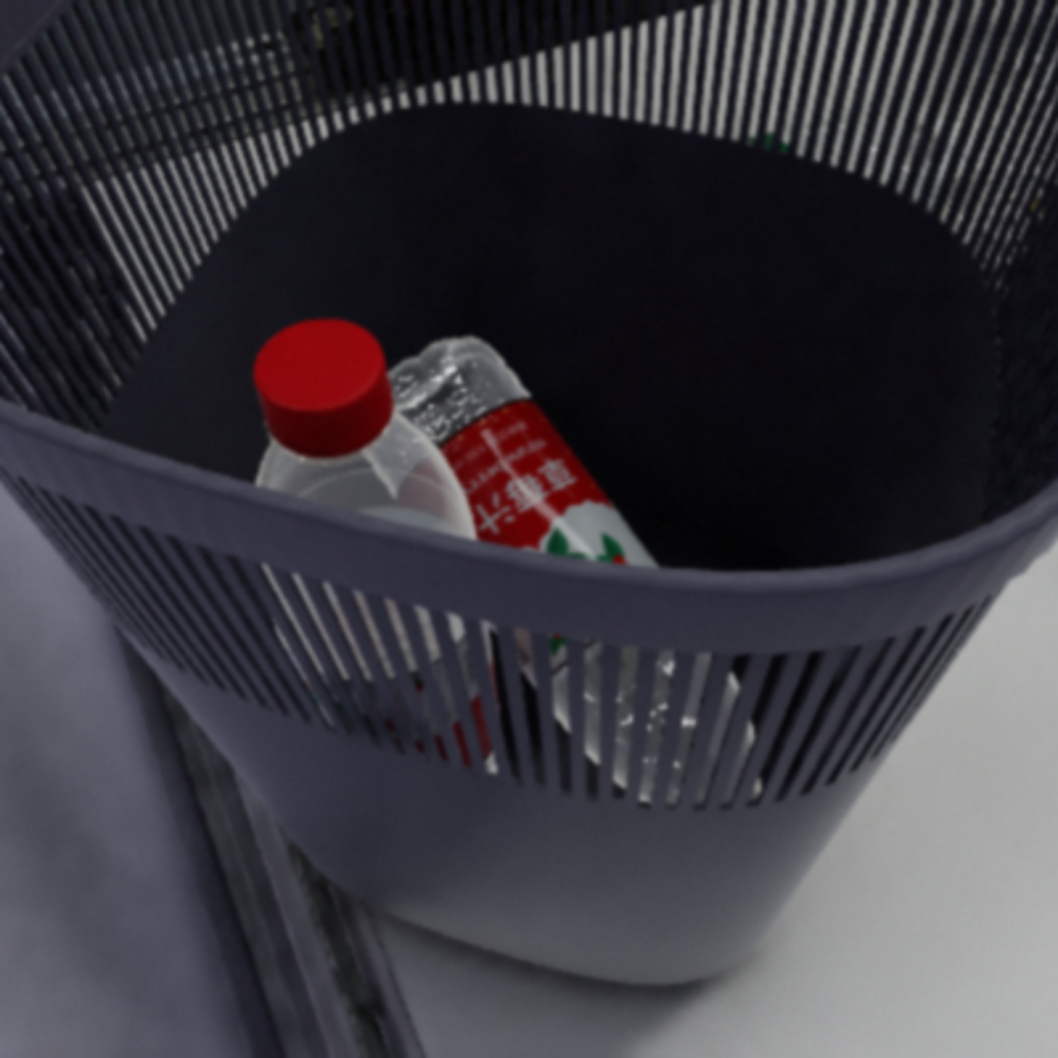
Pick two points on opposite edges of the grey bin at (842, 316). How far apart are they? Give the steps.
Real span ≈ 28.8 cm
Edge pixels: (503, 74), (503, 954)
Span in pixels = 954 − 74 = 880 px
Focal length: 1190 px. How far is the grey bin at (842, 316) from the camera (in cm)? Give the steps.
Distance = focal length × real span ÷ span in pixels = 1190 × 28.8 ÷ 880 = 38.9 cm
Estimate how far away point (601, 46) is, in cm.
37.0
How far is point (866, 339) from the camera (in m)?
0.411
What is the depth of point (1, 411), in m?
0.180
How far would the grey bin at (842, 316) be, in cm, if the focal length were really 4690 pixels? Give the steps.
Distance = focal length × real span ÷ span in pixels = 4690 × 28.8 ÷ 880 = 153.5 cm
